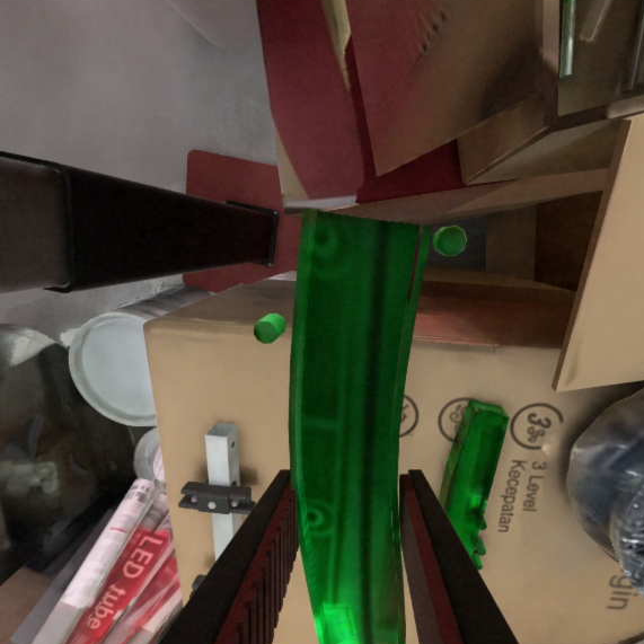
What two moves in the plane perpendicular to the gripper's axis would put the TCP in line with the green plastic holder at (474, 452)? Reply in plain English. The sideways and vertical offset from the gripper's axis to the green plastic holder at (474, 452) is 80 millimeters right and 26 millimeters down.
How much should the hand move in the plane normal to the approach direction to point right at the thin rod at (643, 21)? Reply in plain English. To line the gripper up with the thin rod at (643, 21) in its own frame, it should move 170 millimeters right and 238 millimeters up.
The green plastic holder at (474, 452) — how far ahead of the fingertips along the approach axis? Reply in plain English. 109 millimeters ahead.
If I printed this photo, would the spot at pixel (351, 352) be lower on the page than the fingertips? No.
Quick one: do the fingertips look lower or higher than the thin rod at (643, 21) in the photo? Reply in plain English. In the photo, the fingertips appear lower than the thin rod at (643, 21).
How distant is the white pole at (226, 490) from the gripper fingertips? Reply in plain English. It measures 159 millimeters.
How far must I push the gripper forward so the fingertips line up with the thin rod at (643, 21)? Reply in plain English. 81 millimeters along the approach axis.
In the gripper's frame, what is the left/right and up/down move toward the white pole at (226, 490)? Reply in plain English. It's 91 millimeters left and 56 millimeters down in the gripper's frame.
